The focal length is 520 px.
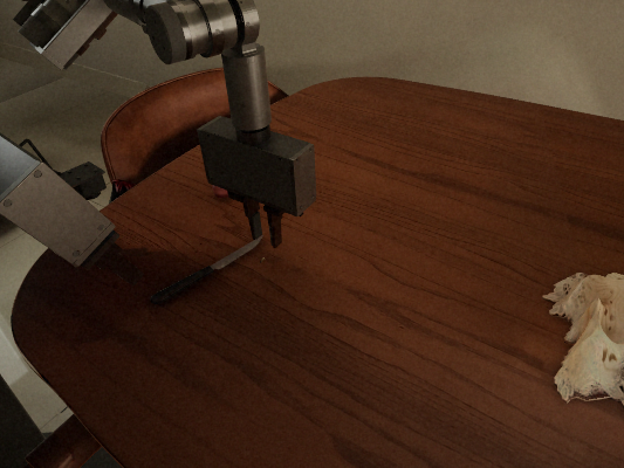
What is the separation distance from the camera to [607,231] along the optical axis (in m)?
0.781

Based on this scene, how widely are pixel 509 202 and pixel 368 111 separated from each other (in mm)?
409

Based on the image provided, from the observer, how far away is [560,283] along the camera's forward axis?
2.260 feet

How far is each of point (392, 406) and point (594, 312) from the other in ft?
0.848

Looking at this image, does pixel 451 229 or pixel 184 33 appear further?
pixel 451 229

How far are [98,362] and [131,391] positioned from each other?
67 millimetres

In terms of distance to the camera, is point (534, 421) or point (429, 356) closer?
point (534, 421)

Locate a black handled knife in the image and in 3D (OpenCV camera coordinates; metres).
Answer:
(156,297), at (-0.209, 0.086, 0.706)

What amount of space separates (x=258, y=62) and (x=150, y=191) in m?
0.435

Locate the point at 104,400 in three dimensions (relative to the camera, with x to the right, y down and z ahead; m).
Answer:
(-0.234, 0.189, 0.596)

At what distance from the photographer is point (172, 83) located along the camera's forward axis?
117.5 centimetres

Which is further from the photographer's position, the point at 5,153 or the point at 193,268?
the point at 193,268

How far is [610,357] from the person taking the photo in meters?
0.561

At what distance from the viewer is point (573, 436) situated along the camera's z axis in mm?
530

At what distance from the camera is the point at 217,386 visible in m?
0.602

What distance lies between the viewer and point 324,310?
684 mm

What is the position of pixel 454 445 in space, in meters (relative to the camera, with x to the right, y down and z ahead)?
(0.147, 0.218, 0.531)

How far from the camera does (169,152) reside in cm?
117.5
